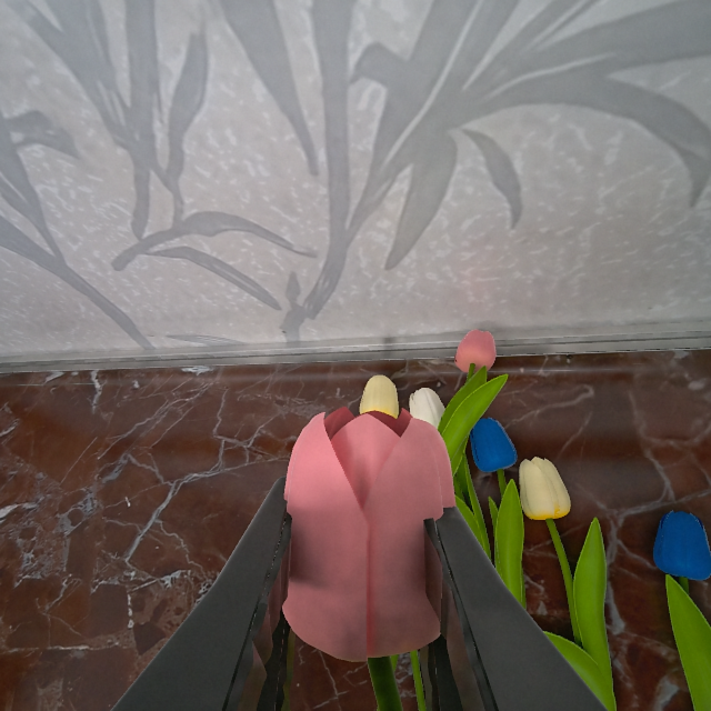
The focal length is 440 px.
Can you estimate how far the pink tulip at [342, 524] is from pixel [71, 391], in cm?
58.9

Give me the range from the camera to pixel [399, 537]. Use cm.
7.6

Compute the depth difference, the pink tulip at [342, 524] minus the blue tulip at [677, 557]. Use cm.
-22.4

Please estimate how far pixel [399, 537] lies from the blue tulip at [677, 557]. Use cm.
32.3

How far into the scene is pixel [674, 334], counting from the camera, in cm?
43.7

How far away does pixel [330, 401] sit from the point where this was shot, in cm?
45.7

